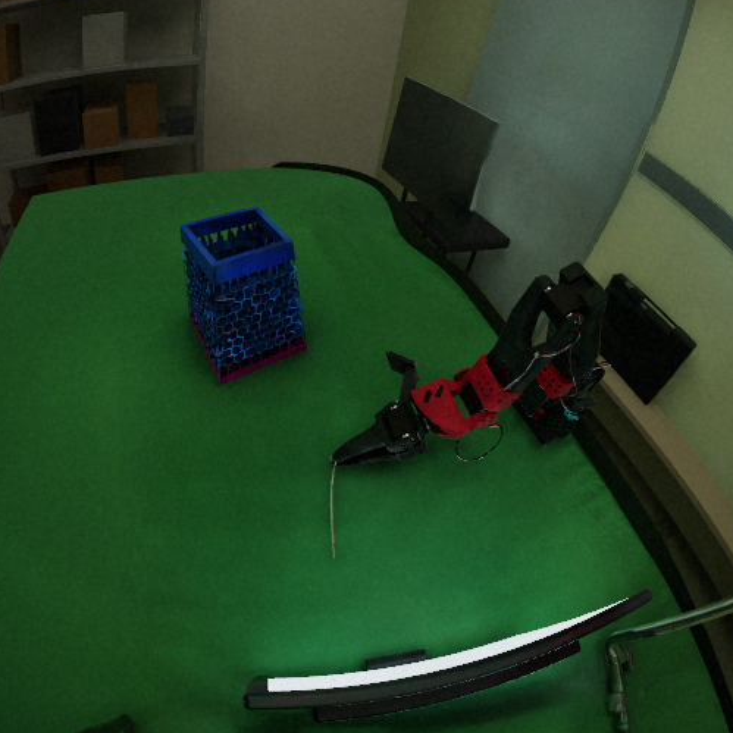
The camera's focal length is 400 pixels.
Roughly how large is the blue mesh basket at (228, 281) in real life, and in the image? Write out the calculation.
Real size ~ 19.8 cm
Opposite edges: (232, 211), (253, 371)
Size in pixels = sqrt((253 - 232)**2 + (371 - 211)**2) = 161 px
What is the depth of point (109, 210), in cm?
78.8
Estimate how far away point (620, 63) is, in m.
1.045
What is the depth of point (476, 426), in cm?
38.3
